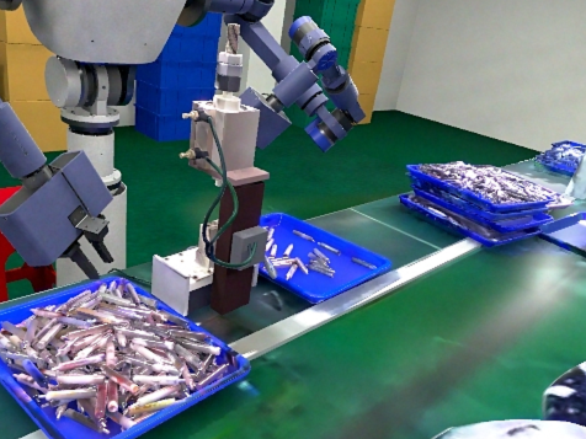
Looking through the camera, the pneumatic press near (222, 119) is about 0.79 metres away.
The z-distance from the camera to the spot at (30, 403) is 0.61 metres.
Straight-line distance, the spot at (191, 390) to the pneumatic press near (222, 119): 0.40 metres.
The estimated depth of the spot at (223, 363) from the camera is 0.75 metres.
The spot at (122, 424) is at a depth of 0.61 metres.
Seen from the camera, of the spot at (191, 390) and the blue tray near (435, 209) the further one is the blue tray near (435, 209).
